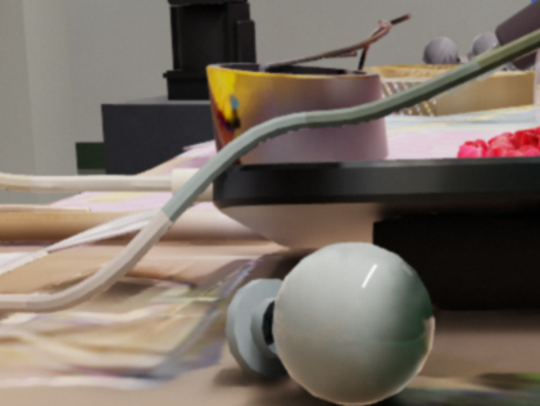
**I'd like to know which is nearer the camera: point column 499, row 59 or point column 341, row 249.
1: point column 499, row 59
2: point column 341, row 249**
2: point column 341, row 249

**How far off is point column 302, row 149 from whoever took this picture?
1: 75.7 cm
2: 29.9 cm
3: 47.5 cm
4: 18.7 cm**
3: 47.5 cm

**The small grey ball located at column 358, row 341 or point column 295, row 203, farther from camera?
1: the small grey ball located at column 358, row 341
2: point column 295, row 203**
2: point column 295, row 203

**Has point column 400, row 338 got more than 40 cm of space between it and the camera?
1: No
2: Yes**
1: No

